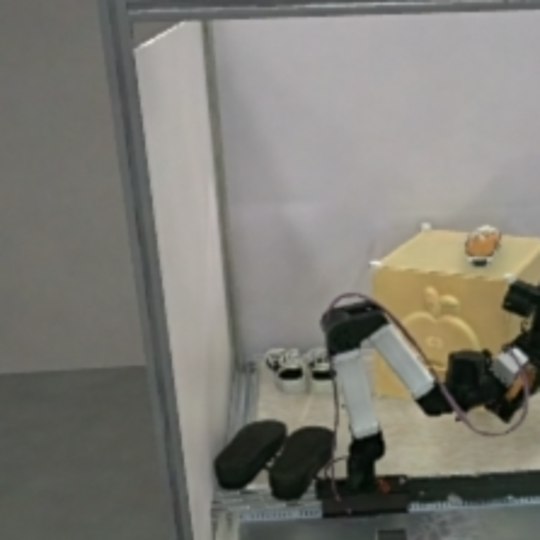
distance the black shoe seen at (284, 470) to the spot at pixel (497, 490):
0.5 m.
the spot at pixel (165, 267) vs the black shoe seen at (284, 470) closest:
The spot at pixel (165, 267).
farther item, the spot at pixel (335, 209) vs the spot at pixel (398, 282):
The spot at pixel (335, 209).
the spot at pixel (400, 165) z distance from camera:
2.4 m.
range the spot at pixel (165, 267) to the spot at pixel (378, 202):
1.2 m.
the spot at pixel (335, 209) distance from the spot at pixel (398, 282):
0.4 m.
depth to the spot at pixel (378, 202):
2.5 m.
